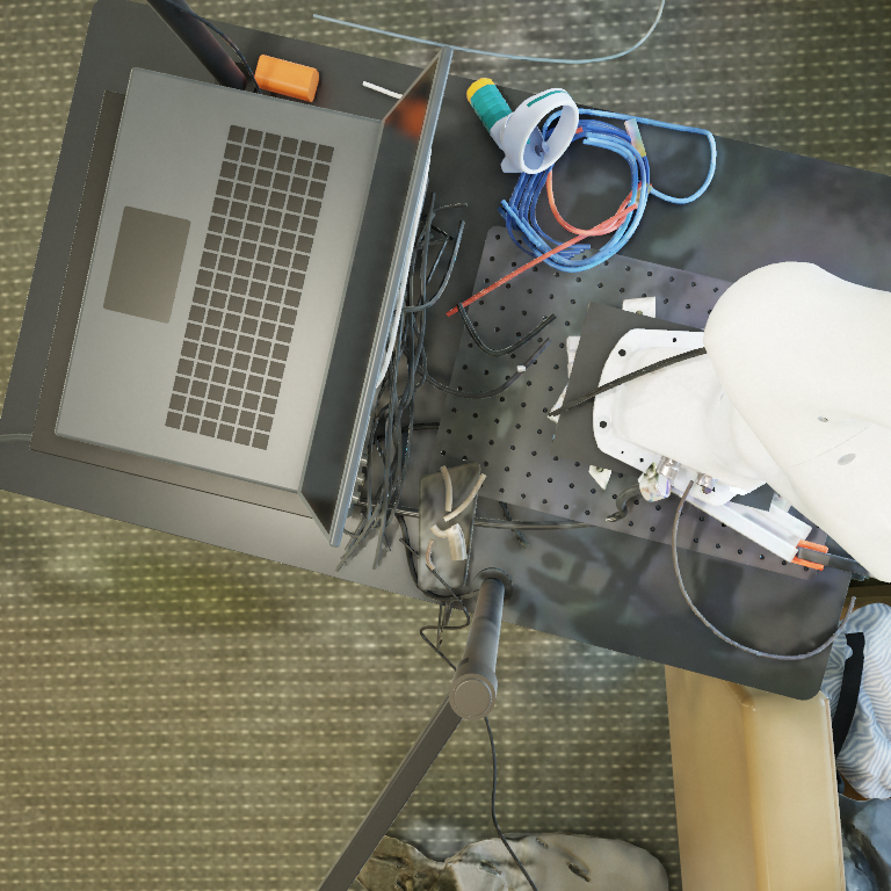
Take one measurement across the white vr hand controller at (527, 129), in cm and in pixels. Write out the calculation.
Actual span ≈ 10.2 cm
Edges: (482, 123), (573, 136)
Span in pixels = √((573 - 482)² + (136 - 123)²) = 92 px
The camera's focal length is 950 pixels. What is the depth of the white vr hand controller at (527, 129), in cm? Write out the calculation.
Depth = focal length · actual span / span in pixels = 950 · 10.2 / 92 = 105.3 cm
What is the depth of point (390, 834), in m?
1.828
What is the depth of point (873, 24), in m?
1.706
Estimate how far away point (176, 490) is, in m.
1.130
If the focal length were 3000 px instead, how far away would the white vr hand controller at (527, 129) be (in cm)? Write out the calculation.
Depth = focal length · actual span / span in pixels = 3000 · 10.2 / 92 = 332.6 cm
